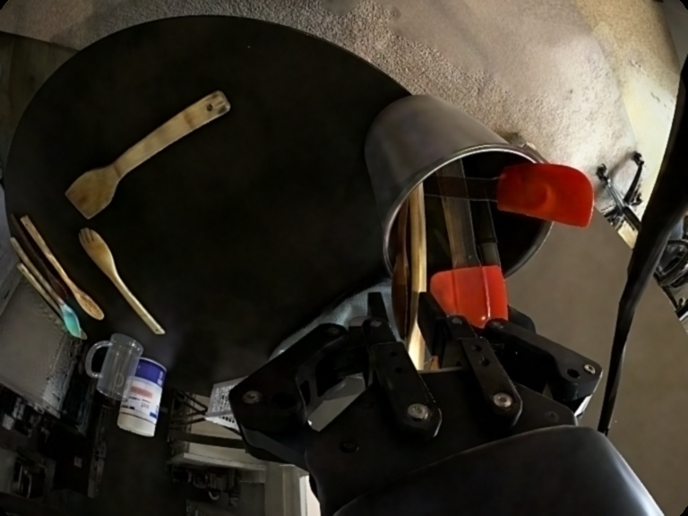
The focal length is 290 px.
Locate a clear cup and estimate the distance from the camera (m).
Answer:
[121, 381], 0.496 m

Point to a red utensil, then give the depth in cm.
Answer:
(563, 200), 13.7 cm

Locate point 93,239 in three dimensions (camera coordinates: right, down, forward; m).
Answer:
(-0.403, -0.030, 0.349)

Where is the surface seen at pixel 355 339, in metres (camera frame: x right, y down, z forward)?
(0.005, 0.035, 0.121)

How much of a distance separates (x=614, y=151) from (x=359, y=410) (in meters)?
1.893

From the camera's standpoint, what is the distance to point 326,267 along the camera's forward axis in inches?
17.31

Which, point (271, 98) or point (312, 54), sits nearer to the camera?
point (312, 54)

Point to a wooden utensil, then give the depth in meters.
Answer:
[103, 189], 0.291 meters

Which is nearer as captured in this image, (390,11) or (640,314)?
(640,314)

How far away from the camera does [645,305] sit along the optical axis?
458 millimetres

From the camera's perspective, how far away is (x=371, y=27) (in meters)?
0.743

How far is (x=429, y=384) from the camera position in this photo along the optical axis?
0.282 ft

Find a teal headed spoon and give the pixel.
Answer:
(71,314)

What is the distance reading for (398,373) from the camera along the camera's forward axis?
0.272ft

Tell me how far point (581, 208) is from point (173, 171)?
0.394m

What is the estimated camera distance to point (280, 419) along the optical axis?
0.238 feet

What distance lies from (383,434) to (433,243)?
0.801 ft

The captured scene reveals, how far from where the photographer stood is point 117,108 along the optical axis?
23.3 cm

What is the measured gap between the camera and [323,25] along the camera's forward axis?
73.2 centimetres

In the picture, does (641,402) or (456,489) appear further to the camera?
(641,402)
